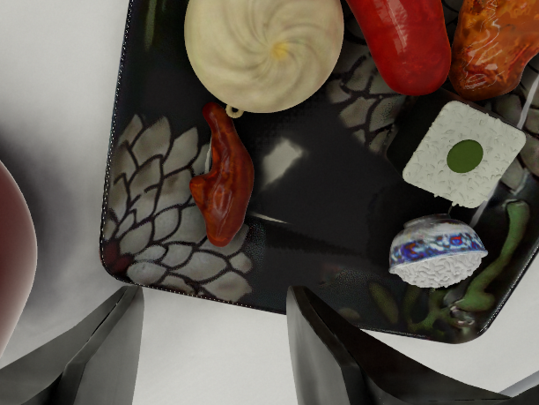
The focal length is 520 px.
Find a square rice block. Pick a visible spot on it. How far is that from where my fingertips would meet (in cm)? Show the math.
Where the fingertips would meet: pixel (212, 280), depth: about 14.4 cm
Square rice block: pixel (470, 154), depth: about 20.8 cm
Forward = object depth - fingertip depth = 20.8 - 14.4 = 6.4 cm
Right of the fingertips: about 10.1 cm
Down from the fingertips: about -4.2 cm
Distance = sqrt(forward^2 + right^2 + down^2) = sqrt(6.4^2 + 10.1^2 + (-4.2)^2) = 12.7 cm
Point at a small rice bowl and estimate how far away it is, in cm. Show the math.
Pixel: (419, 255)
Edge pixels: (399, 231), (471, 274)
Apparent span = sqrt((471 - 399)^2 + (274 - 231)^2) = 84 px
True span: about 3.6 cm
Depth = focal length * true span / apparent span = 520 * 3.6 / 84 = 22.3 cm
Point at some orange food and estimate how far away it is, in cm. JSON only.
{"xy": [521, 26], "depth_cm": 19.4}
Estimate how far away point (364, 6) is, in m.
0.183
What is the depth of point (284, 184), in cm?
23.9
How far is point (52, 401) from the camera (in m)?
0.083
